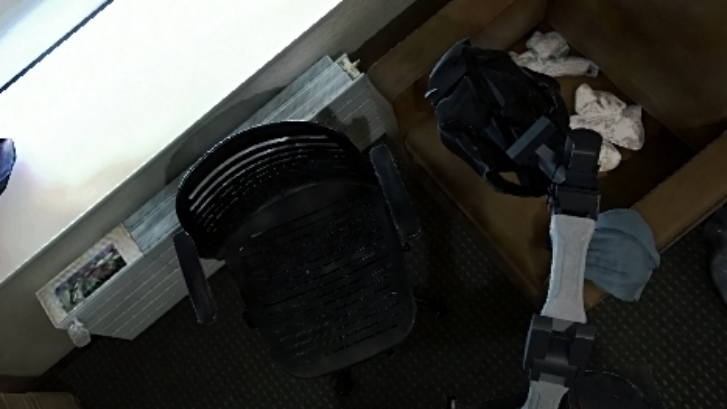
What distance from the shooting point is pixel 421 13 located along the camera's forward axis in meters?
2.20

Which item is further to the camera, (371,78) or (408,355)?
(408,355)

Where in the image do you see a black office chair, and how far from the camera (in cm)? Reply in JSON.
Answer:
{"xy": [220, 243], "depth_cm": 187.3}

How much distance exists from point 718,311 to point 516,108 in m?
1.20

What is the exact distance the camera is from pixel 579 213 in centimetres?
123.7

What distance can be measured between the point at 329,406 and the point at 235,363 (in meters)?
0.34

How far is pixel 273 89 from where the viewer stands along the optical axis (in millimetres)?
1968

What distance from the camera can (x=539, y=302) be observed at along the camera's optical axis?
2.08 meters

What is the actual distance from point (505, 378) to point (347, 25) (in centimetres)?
116.4

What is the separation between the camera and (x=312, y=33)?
1877 mm

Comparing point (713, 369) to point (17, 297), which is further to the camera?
point (713, 369)

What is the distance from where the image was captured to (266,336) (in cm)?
194.7

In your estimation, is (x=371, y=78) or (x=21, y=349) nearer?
(x=371, y=78)

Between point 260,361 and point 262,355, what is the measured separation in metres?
0.02

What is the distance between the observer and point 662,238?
1662 millimetres

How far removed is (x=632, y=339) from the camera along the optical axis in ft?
7.44

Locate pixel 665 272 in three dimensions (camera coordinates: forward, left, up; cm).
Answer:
(229.8, -90.9, -20.6)

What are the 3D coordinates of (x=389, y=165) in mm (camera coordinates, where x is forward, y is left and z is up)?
(1769, -62, 93)
